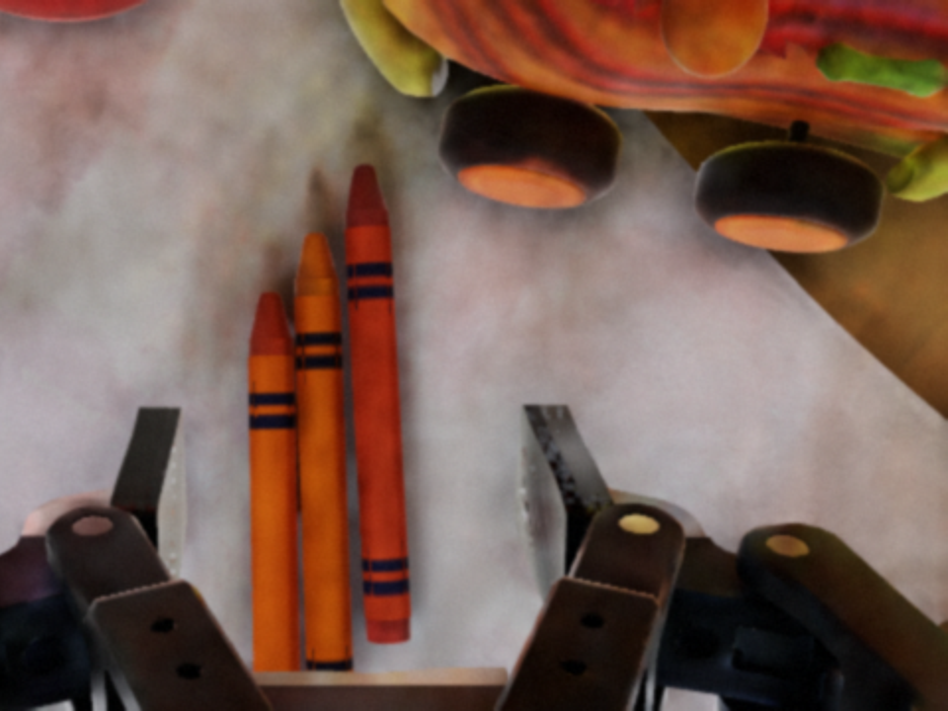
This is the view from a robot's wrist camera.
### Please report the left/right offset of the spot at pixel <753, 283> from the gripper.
Approximately 7.1 centimeters right.

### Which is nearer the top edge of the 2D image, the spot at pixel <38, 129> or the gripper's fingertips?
The spot at pixel <38, 129> is closer to the top edge than the gripper's fingertips.

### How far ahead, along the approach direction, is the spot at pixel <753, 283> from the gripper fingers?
Estimated 2.2 centimeters.

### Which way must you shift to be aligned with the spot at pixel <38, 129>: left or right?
From what I can see, left.

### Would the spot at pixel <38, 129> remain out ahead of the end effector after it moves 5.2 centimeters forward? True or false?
False.

